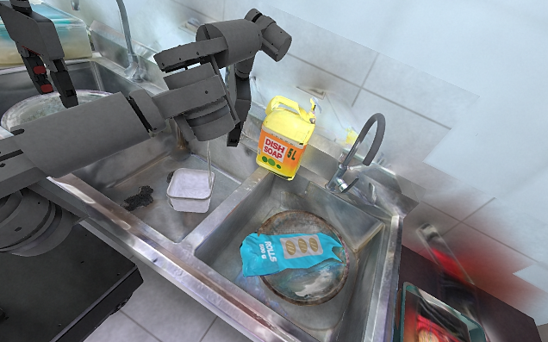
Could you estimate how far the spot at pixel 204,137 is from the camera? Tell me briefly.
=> Approximately 400 millimeters.
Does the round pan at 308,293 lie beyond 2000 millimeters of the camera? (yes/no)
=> No.
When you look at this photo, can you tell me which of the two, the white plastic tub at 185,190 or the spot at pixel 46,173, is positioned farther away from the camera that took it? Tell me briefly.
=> the white plastic tub at 185,190
